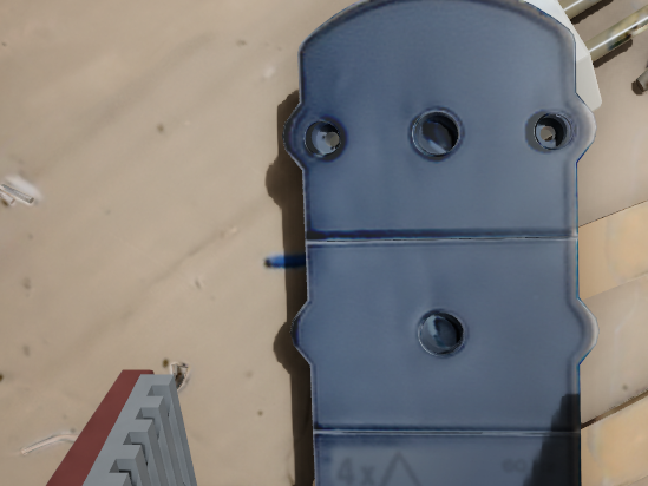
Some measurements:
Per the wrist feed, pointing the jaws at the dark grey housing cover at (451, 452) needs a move down.
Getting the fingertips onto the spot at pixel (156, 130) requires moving 2.2 in to the left, 0.6 in up and 2.8 in forward.
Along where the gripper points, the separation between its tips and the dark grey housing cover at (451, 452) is 0.9 in.
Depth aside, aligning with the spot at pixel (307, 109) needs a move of 0.8 in to the left and 1.1 in up.
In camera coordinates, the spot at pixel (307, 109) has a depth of 4.8 in.
